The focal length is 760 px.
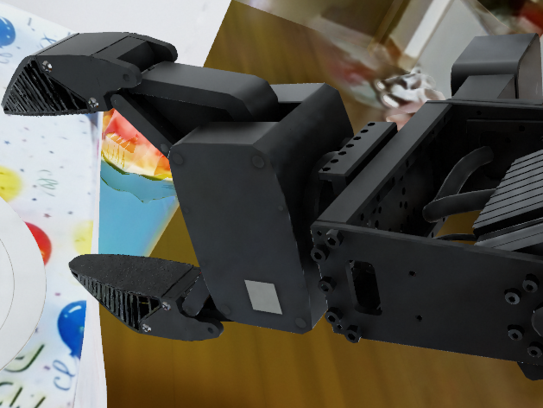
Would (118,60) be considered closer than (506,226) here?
No

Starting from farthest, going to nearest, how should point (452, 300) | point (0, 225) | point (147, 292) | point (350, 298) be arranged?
point (0, 225)
point (147, 292)
point (350, 298)
point (452, 300)

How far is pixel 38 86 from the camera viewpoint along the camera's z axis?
31.3 centimetres

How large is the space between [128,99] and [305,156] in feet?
0.25

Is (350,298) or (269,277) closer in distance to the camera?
(350,298)

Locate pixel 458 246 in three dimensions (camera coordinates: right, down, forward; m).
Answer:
(0.051, 0.012, 0.208)

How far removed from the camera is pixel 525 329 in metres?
0.21

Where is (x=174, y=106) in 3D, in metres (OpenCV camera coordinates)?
(-0.037, -0.037, 0.291)

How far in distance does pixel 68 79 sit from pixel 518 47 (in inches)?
7.33

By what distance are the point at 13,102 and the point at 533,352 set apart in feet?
0.78

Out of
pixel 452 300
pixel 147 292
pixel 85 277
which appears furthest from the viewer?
pixel 85 277

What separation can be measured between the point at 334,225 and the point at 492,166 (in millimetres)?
97

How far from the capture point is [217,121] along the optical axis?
11.16 inches

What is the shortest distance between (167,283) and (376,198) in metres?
0.14

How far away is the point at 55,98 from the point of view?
31.2 cm

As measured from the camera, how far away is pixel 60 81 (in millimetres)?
304

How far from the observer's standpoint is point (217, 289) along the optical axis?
0.975 ft

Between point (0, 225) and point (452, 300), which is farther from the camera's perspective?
point (0, 225)

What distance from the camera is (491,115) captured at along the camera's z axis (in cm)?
28.6

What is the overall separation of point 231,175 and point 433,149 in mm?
86

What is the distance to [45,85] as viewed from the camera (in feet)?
1.02

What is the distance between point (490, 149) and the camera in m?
0.29

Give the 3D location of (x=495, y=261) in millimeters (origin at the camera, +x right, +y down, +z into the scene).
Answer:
(60, 15, 204)
